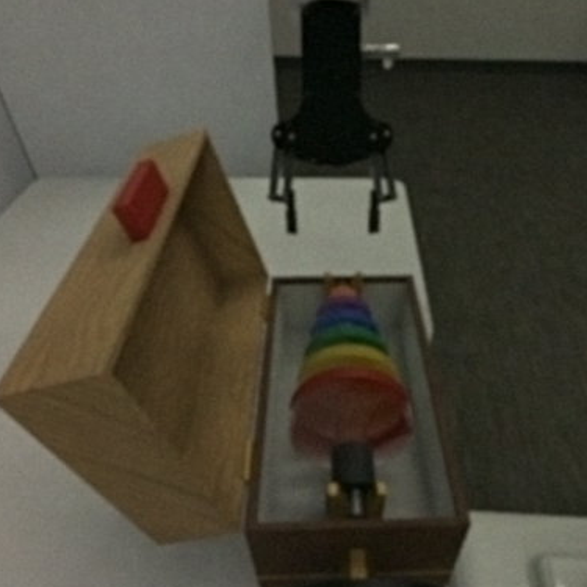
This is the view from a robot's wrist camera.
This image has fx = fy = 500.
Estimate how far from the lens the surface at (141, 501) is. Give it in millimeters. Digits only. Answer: 195
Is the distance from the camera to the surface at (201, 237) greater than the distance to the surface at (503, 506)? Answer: no
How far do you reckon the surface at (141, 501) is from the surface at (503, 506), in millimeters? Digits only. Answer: 1176
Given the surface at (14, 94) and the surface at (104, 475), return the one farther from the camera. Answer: surface at (14, 94)
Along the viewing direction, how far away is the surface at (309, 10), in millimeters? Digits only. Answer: 393
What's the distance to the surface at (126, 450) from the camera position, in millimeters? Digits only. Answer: 175
